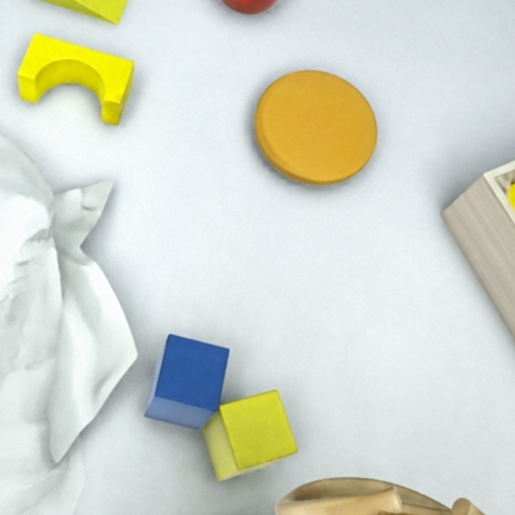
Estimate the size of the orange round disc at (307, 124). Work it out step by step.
Actual size ≈ 7.2 cm
Endpoints: (259, 100), (371, 156)
Size in pixels = √((371 − 259)² + (156 − 100)²) = 125 px
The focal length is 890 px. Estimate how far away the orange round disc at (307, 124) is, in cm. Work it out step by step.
Distance = focal length × actual size ÷ size in pixels = 890 × 7.2 ÷ 125 = 51.3 cm
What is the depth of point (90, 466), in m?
0.444
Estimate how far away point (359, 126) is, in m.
0.521
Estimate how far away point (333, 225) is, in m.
0.514
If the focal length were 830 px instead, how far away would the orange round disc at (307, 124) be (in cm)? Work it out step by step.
Distance = focal length × actual size ÷ size in pixels = 830 × 7.2 ÷ 125 = 47.8 cm
